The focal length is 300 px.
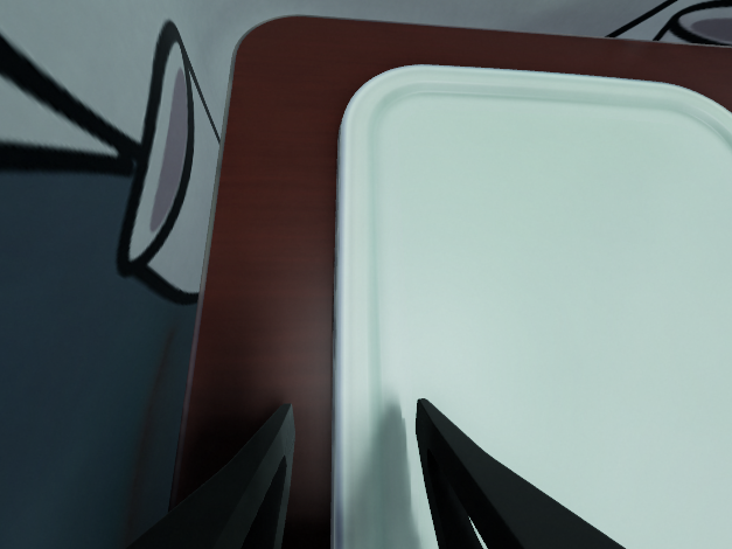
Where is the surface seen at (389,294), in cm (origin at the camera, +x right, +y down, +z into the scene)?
(1.0, 0.9, 13.5)

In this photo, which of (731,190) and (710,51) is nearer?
(731,190)

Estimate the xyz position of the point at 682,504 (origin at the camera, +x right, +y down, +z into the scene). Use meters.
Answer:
(0.122, 0.089, 0.119)

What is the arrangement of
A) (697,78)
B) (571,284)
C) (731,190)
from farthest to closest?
(697,78) → (731,190) → (571,284)

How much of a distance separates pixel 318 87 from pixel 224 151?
0.068 meters

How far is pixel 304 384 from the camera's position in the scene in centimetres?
12.3

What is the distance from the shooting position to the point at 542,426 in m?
0.123

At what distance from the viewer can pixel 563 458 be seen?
11.9 centimetres

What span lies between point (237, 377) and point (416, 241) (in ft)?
0.323

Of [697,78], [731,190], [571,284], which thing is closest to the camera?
[571,284]

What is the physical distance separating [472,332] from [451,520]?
0.071 m

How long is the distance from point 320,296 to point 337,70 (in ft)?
0.462

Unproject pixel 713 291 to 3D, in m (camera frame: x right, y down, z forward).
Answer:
(0.169, 0.009, 0.153)

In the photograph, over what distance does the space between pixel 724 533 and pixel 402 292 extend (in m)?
0.151

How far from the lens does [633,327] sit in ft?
0.466

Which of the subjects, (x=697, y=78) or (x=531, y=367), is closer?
(x=531, y=367)

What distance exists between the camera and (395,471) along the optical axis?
11.1 centimetres

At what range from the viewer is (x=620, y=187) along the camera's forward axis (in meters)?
0.170

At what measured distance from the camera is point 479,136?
172 millimetres

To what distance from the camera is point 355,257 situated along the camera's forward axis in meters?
0.135

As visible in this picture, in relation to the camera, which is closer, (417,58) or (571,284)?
(571,284)

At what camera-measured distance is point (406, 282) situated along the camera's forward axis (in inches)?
5.42

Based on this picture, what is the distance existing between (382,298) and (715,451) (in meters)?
0.150
